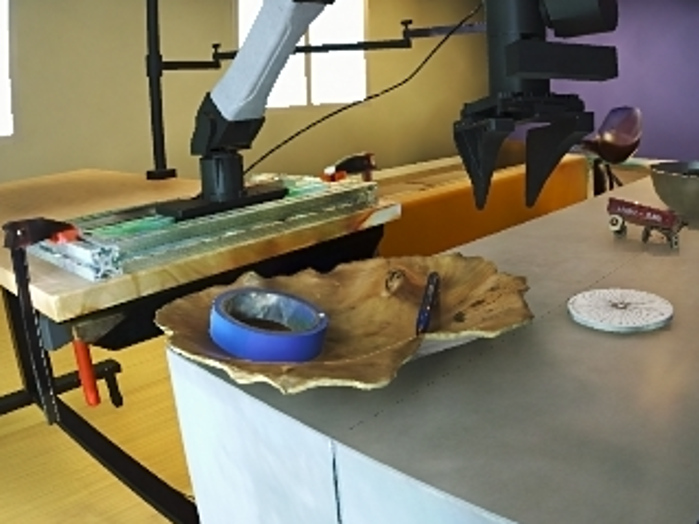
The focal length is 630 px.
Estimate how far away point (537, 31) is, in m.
0.544
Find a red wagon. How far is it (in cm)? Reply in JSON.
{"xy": [629, 211], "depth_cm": 81.6}
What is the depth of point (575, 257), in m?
0.773
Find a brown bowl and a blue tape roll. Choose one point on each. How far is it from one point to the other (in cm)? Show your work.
Brown bowl: pixel (360, 292), depth ≈ 58.8 cm
Blue tape roll: pixel (224, 308), depth ≈ 48.3 cm
Difference across the image ≈ 10.2 cm
Depth difference = 58.8 - 48.3 = 10.5 cm
Total distance = sqrt(difference across the image^2 + depth difference^2) = sqrt(10.2^2 + 10.5^2) = 14.6 cm
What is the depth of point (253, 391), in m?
0.448
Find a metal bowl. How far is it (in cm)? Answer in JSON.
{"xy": [675, 189], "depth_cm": 93.4}
